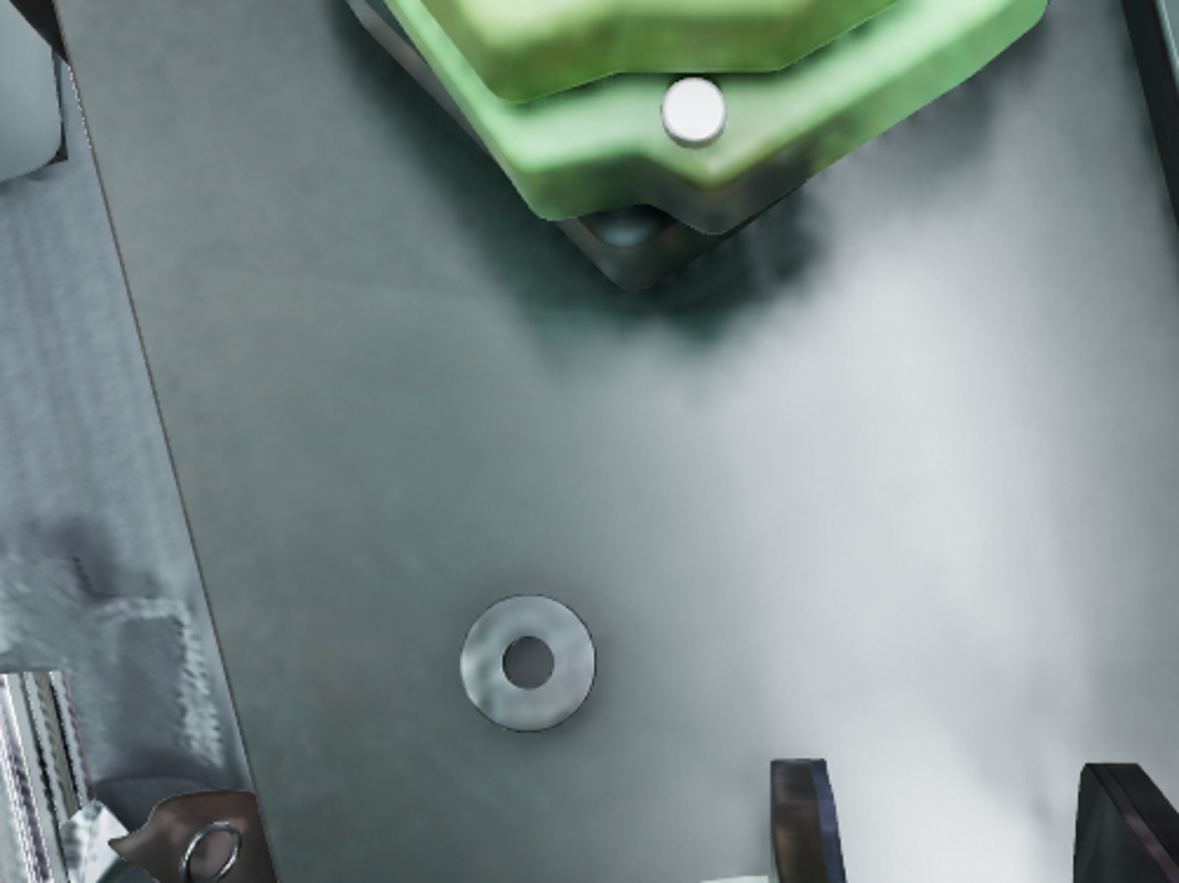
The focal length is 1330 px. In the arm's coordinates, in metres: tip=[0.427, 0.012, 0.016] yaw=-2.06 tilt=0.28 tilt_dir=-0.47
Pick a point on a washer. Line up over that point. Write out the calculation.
Washer: at (569, 686)
Spot straight below the gripper: (923, 799)
Gap right in the image ≈ -0.050 m
Gap up in the image ≈ 0.015 m
Image right, in the arm's axes = (cos(yaw), sin(yaw)) = (cos(-2.06), sin(-2.06)) = (-0.470, -0.883)
Image up, in the arm's axes = (-sin(yaw), cos(yaw)) = (0.883, -0.470)
Move = gap right × image right + gap up × image up = -0.050 × (-0.470, -0.883) + 0.015 × (0.883, -0.470) = (0.037, 0.037) m
New position = tip + move = (0.427, 0.012) + (0.037, 0.037) = (0.464, 0.049) m
Length of the move = √(0.037² + 0.037²) = 0.052 m
Lined up to begin with (within 0.02 m)? 0.052 ≥ 0.02, so no
